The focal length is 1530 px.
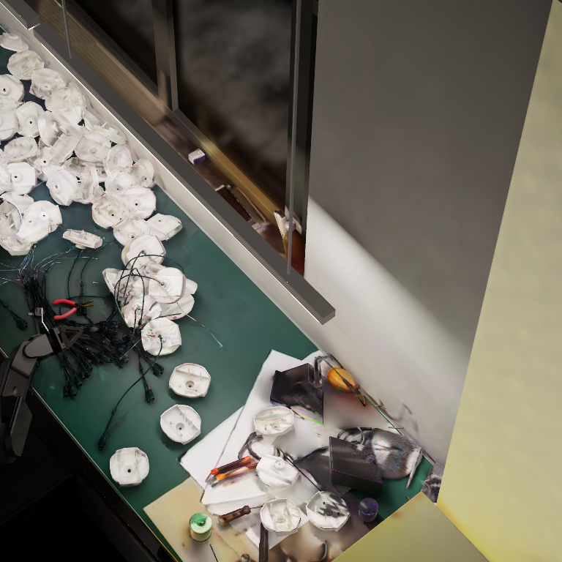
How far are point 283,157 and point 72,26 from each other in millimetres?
1003

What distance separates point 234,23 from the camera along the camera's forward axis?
397.3 cm

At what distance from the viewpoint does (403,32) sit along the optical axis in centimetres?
312.3

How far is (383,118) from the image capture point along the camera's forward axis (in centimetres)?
338.5

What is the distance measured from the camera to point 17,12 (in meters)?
4.164

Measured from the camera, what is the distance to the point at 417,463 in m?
4.183

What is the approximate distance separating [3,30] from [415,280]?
6.657 feet

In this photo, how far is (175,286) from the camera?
433.9cm

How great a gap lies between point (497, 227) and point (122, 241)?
1.609 meters

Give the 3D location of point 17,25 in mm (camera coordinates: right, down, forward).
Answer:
(-855, -832, 4977)

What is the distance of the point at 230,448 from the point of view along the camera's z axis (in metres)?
4.205

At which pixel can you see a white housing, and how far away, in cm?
(134, 454), 417.8 cm

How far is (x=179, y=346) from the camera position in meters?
4.392

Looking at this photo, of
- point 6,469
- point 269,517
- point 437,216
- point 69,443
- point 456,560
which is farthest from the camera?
point 69,443

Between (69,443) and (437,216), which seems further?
(69,443)

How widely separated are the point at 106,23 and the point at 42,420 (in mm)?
1344

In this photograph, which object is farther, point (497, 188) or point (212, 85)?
point (212, 85)

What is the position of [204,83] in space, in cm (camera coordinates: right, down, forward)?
(-21.6, -55.8, 433.2)
